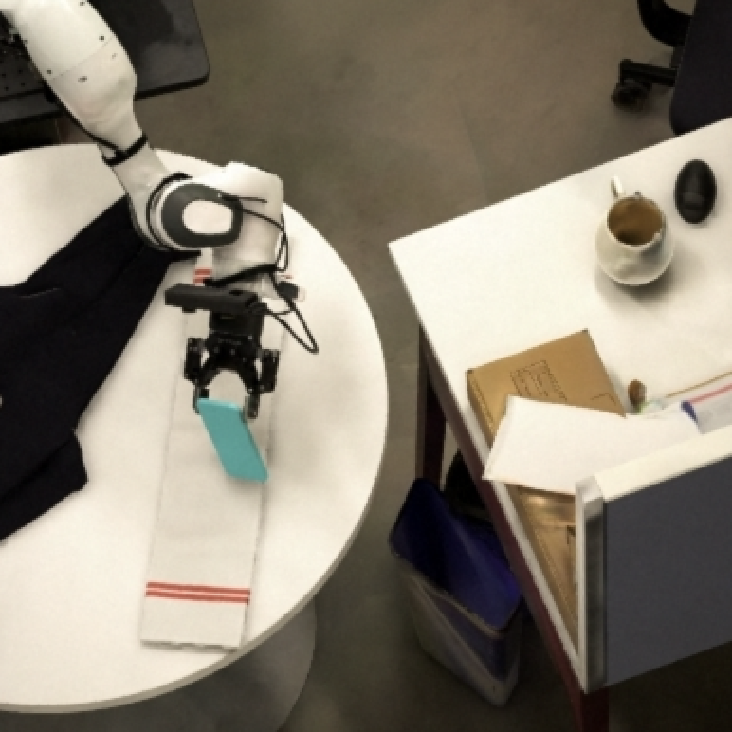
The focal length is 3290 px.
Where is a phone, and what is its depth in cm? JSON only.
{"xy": [228, 444], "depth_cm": 452.9}
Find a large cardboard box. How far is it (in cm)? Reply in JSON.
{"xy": [575, 366], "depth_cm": 456.2}
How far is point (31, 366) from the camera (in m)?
4.715
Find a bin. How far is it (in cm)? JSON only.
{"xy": [467, 638], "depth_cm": 500.7}
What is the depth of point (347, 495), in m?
4.576
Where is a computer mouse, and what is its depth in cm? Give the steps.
Position in the image: (698, 194)
Endpoints: (695, 159), (695, 223)
Span in pixels = 223 − 159 = 64 px
Physical span ≈ 9.6 cm
Distance from the camera = focal length × physical span ÷ span in pixels = 3290 × 9.6 ÷ 64 = 493.5 cm
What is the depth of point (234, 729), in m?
5.194
